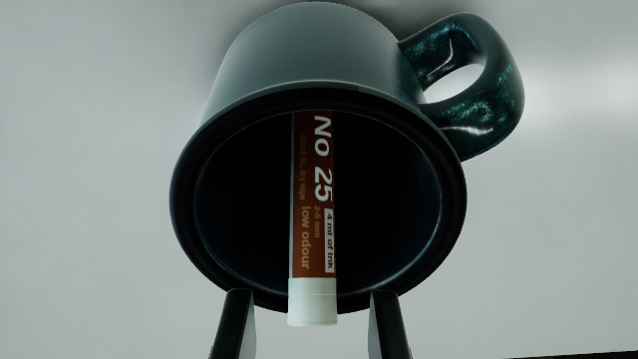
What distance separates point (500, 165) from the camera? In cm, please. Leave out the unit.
28.6
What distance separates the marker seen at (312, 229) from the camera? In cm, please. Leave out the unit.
20.0
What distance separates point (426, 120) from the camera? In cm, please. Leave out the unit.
16.1
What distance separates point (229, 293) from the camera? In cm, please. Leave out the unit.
13.9
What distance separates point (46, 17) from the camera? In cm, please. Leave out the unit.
23.4
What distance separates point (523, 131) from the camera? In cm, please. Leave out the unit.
27.3
